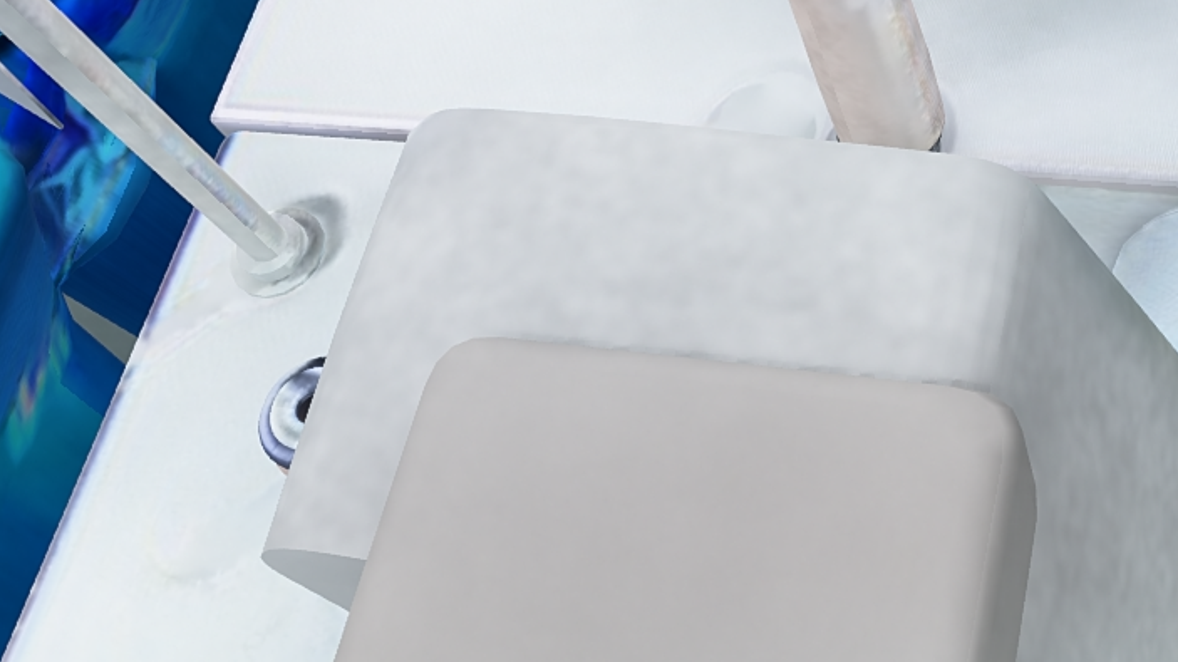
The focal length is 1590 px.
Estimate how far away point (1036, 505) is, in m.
0.299
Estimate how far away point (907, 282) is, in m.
0.294
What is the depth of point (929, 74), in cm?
52.5
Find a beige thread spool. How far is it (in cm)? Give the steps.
Location: (878, 37)
Endpoints: (804, 48), (914, 10)
Apparent span = sqrt((914 - 804)^2 + (48 - 10)^2) = 116 px
Physical span: about 3.7 cm
Distance = focal length * physical span / apparent span = 1590 * 3.7 / 116 = 50.7 cm
